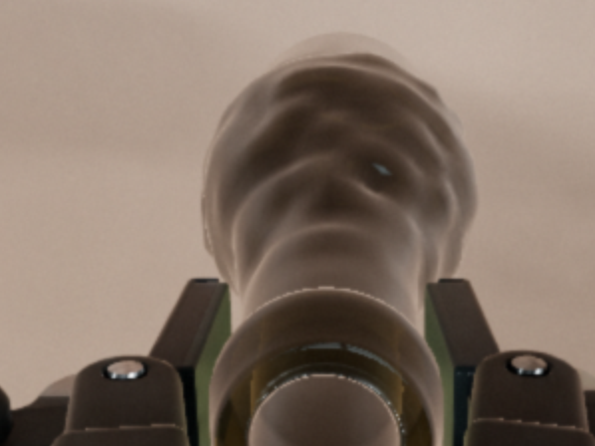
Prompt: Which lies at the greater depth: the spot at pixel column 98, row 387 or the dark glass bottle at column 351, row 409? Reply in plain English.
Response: In terms of distance to the camera, between the spot at pixel column 98, row 387 and the dark glass bottle at column 351, row 409 the larger belongs to the dark glass bottle at column 351, row 409.

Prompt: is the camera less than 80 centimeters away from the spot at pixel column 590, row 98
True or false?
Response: true

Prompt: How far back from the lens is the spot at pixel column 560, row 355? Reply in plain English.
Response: In this image, the depth of the spot at pixel column 560, row 355 is roughly 52.8 centimeters.

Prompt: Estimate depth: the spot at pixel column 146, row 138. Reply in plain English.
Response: The depth of the spot at pixel column 146, row 138 is 50.5 centimeters.

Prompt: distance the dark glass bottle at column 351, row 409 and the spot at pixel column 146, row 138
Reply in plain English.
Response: As the crow flies, the dark glass bottle at column 351, row 409 to the spot at pixel column 146, row 138 is 36.7 centimeters.

